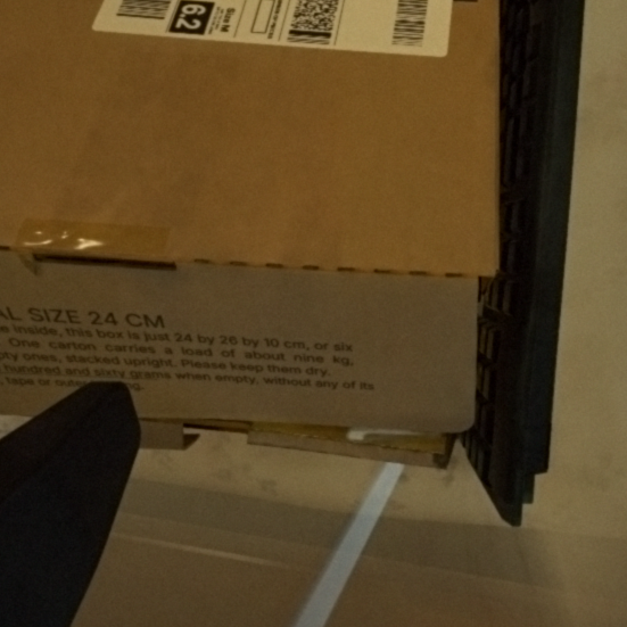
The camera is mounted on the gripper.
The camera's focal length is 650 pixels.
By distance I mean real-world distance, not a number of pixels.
Could you work out the distance between point (371, 229) and point (427, 458)?
=> 13.1 cm
At what distance from the camera does point (427, 458) appear?
=> 31.4 cm
Camera-to-point (43, 308) range?
=> 27.5 cm
Depth estimate for point (522, 370), please.
=> 27.3 cm
How far is point (124, 291) located from point (43, 308)?
=> 3.4 cm
Give me the depth of point (270, 341).
=> 26.6 cm
